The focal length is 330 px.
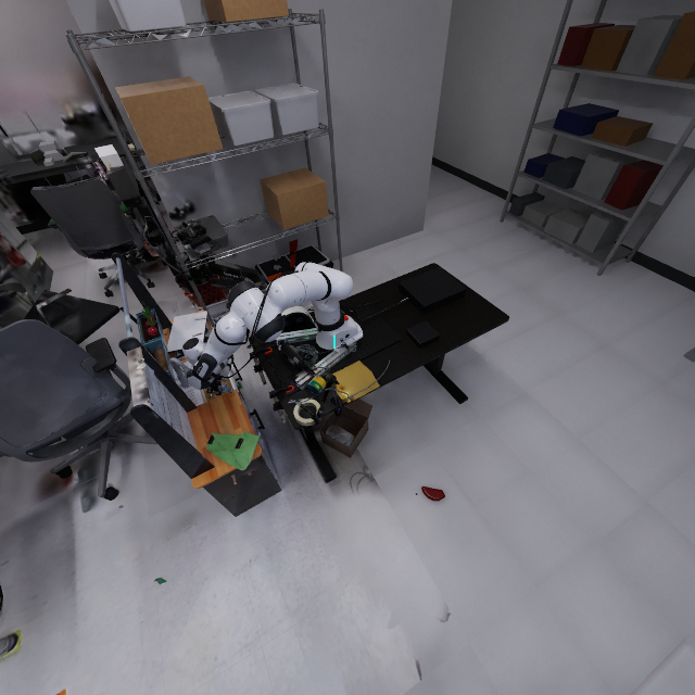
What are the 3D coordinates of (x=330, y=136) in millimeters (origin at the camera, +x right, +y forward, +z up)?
(-109, 2111, 1369)

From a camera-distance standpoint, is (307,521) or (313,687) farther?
(307,521)

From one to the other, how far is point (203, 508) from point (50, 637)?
0.767 meters

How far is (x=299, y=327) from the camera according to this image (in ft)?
5.574

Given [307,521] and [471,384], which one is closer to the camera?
[307,521]

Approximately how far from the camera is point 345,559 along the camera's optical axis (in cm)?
161.9

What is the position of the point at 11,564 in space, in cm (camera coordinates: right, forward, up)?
(-173.9, 168.6, -112.1)

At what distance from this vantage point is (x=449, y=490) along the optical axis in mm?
1812

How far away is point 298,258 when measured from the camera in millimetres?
2849

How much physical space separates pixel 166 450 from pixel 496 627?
5.166ft

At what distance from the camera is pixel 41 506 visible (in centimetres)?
187.3

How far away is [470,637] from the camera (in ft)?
4.605

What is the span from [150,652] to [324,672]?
2.529ft

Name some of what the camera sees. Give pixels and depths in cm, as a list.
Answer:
- green cloth [219,446]: 143.7 cm

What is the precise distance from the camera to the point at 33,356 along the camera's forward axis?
4.626 feet

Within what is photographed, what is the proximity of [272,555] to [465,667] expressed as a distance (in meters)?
0.958

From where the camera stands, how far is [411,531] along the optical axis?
1686mm
